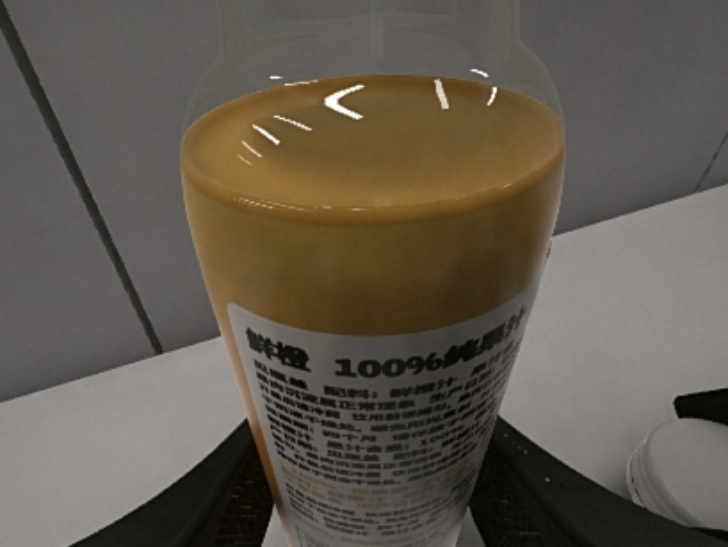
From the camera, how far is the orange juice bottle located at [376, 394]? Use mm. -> 50
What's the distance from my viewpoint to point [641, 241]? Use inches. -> 11.4
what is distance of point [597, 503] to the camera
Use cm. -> 7.0
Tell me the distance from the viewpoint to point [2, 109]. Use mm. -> 132
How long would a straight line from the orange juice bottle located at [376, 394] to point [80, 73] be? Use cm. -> 15.7
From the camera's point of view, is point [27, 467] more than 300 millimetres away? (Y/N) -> N.
